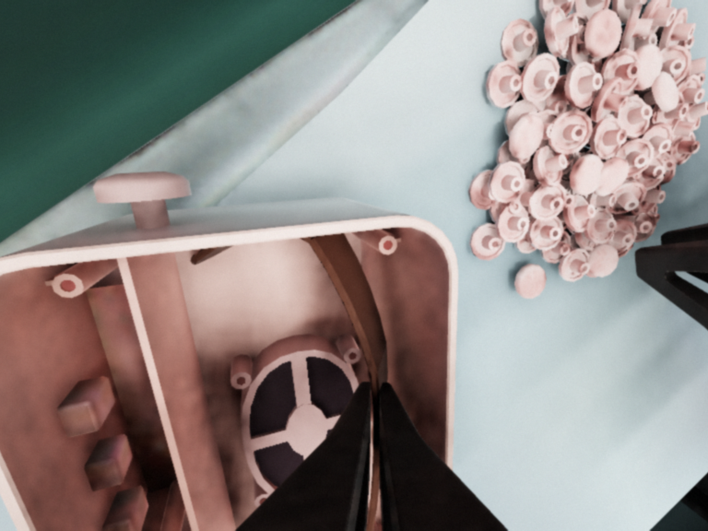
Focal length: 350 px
Question: Should the jaws be shifted right to match up with the pink button seen at (516, 37)?
A: No
B: Yes
Answer: B

Question: Report the depth value at the pink button seen at (516, 37).
A: 101.4cm
B: 12.7cm
C: 25.4cm
D: 50.7cm
Answer: B

Question: How much higher or lower than the tool line is the pink button seen at (516, 37), as seen by the wrist camera?
A: down 10.9cm
B: up 10.9cm
Answer: B

